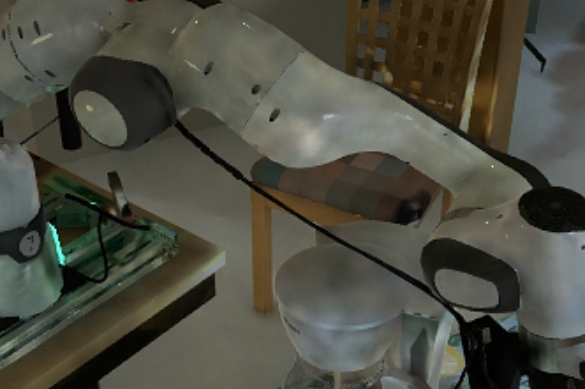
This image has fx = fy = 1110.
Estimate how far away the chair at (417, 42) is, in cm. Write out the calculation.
Real size ≈ 35.3 cm
Opposite edges: (347, 28), (480, 55)
Size in pixels = sqrt((480 - 347)^2 + (55 - 28)^2) = 136 px
Distance = focal length * real size / size in pixels = 1110 * 35.3 / 136 = 288.1 cm
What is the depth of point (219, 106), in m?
1.100
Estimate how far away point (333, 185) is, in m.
2.589
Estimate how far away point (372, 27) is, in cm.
278.7
